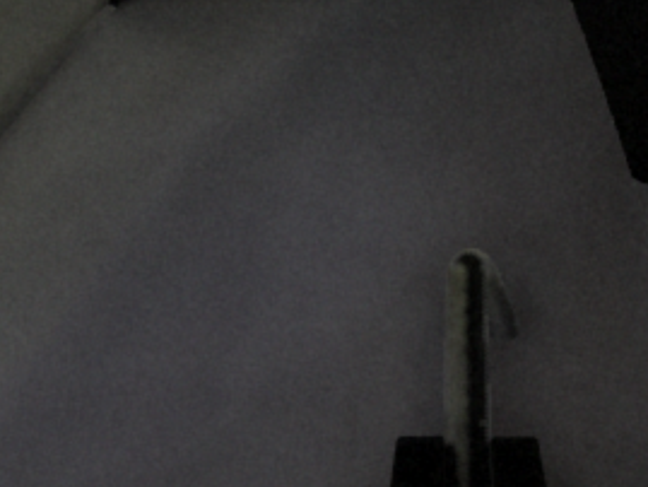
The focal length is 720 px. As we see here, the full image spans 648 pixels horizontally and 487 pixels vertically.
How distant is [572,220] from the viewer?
17.0 centimetres

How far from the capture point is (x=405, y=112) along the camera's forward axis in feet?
0.81

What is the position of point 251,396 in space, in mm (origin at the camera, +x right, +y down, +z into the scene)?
(-18, 38, 177)

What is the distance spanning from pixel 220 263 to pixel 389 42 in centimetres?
13.3

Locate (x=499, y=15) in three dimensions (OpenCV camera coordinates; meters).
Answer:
(0.069, -0.094, 0.277)

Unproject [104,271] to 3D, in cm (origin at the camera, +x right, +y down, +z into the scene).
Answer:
(-8.4, 0.9, 26.6)

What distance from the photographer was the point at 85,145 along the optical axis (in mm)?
394

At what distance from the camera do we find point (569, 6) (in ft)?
0.85

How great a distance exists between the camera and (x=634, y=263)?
150mm

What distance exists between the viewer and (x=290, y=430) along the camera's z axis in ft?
0.53

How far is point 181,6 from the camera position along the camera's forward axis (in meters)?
0.56

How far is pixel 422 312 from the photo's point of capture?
170mm

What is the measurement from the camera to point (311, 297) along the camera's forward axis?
19.5 cm
